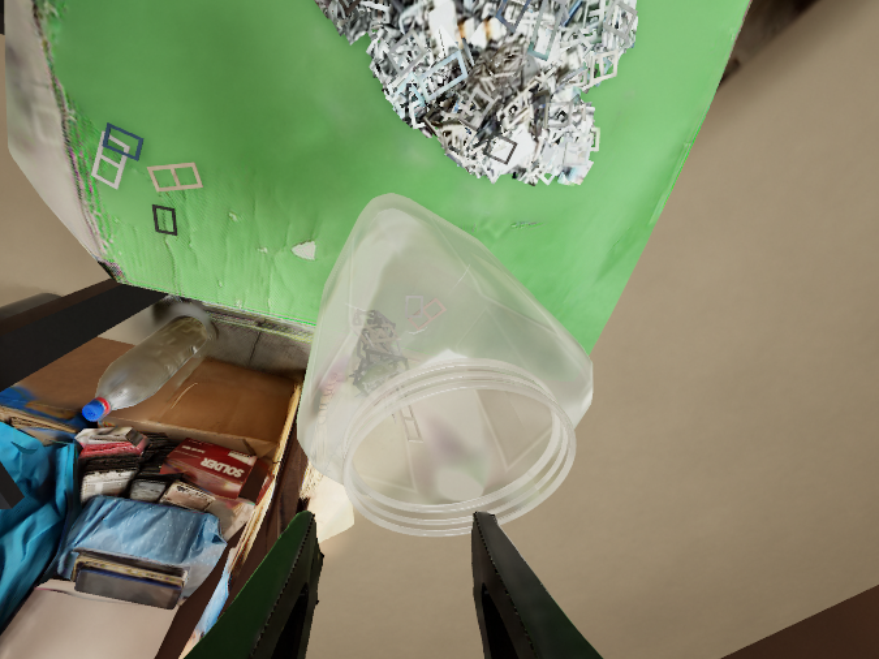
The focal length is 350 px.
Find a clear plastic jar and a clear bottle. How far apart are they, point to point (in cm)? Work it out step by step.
Clear plastic jar: at (404, 319), depth ≈ 10.9 cm
Clear bottle: at (167, 354), depth ≈ 64.0 cm
Difference across the image ≈ 41.7 cm
Depth difference = 64.0 - 10.9 = 53.1 cm
Total distance = √(difference across the image² + depth difference²) = √(41.7² + 53.1²) = 67.5 cm
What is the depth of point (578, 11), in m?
0.205
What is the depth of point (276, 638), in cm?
6.1
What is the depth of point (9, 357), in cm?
31.9
